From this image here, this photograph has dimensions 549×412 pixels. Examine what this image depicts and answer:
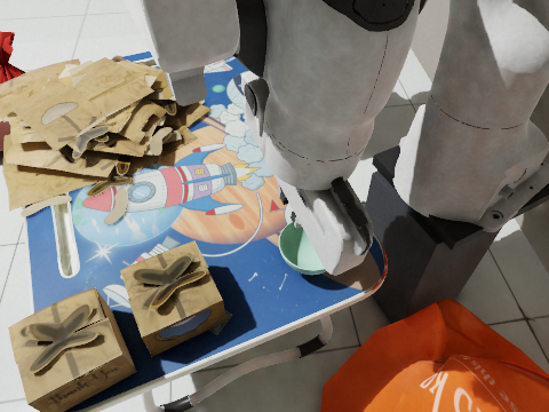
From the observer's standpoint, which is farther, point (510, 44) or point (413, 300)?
point (413, 300)

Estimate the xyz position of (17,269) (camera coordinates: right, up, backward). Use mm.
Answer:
(-476, -118, -830)

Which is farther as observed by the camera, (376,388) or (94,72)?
(94,72)

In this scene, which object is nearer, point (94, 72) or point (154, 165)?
point (154, 165)

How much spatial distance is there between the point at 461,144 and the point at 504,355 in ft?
1.058

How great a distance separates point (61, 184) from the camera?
599 millimetres

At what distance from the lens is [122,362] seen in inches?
16.14

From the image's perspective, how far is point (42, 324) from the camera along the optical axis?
40.7 centimetres

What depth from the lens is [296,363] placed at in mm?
700

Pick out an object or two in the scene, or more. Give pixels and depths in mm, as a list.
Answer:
- flattened brown cardboard (65, 112): 619 mm
- brown box (79, 332): 410 mm

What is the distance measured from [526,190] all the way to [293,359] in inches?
17.10

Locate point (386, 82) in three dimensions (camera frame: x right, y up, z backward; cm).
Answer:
(6.9, 7.6, -26.2)

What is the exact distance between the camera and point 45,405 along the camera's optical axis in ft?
1.286

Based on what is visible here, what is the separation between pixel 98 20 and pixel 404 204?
4.184 feet

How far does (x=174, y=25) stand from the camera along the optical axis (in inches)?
6.39

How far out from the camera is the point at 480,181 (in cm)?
48.0

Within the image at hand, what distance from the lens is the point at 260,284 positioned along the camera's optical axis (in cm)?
49.6

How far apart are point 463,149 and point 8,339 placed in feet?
2.502
